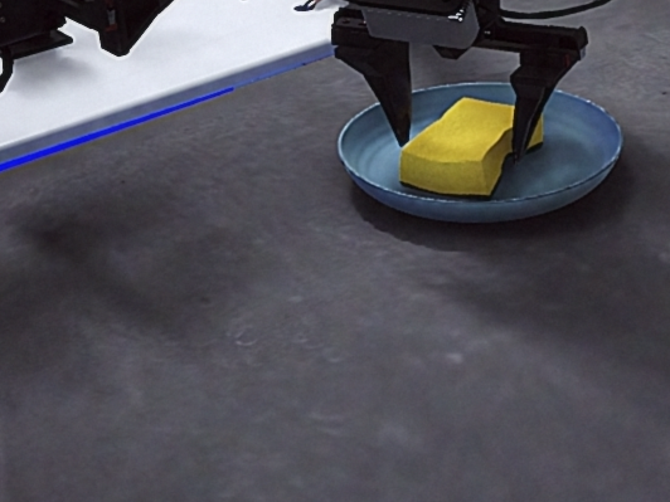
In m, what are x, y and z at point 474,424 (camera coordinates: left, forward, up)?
(-0.070, 0.627, -0.088)

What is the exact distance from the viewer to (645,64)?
102.7 cm

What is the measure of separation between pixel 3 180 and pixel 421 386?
0.407 metres

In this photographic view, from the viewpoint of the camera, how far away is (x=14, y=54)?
1.129 meters

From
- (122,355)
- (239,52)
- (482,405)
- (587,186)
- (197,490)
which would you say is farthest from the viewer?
(239,52)

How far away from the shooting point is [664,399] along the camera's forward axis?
2.072 feet

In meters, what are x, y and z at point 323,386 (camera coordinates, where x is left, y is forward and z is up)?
(0.006, 0.667, -0.072)

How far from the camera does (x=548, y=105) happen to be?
927 millimetres

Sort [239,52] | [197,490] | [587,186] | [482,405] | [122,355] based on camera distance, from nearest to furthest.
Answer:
[197,490], [482,405], [122,355], [587,186], [239,52]

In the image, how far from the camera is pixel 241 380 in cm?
67.8

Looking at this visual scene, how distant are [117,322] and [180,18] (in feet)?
1.744

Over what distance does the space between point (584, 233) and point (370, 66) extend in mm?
177

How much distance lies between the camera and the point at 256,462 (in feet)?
2.021

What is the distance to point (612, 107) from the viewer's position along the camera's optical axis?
95.6 cm

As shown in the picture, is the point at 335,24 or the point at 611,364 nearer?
the point at 611,364

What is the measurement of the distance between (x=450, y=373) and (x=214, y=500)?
0.489 ft

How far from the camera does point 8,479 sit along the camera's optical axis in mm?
621

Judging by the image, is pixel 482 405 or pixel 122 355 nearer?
pixel 482 405

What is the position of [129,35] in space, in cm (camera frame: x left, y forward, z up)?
(12.5, 77.5, 13.1)

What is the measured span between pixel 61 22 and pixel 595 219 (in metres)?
0.364

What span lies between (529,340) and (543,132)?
269 mm

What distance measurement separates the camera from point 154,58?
43.96 inches
